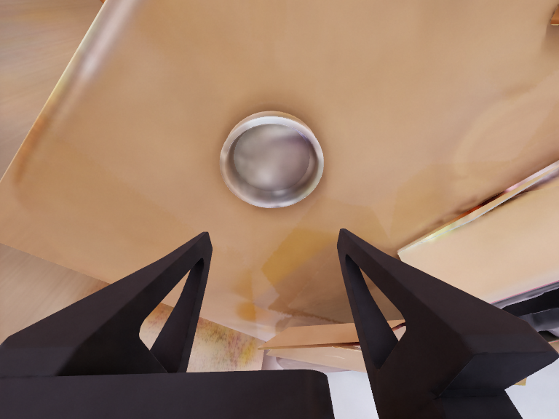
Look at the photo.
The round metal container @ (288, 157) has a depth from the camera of 172 mm.
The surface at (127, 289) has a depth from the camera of 62 mm.
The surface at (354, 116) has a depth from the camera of 156 mm.
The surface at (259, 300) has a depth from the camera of 357 mm.
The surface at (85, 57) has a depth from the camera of 126 mm.
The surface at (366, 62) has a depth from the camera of 133 mm.
